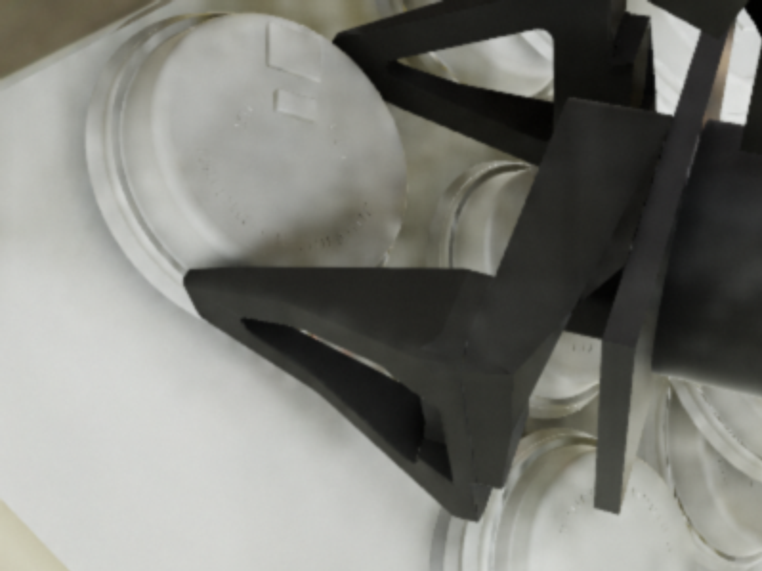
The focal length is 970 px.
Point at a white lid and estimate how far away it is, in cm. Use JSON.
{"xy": [163, 126], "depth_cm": 20.9}
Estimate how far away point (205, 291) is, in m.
0.21
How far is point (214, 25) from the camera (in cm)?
22.4
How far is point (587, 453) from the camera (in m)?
0.27
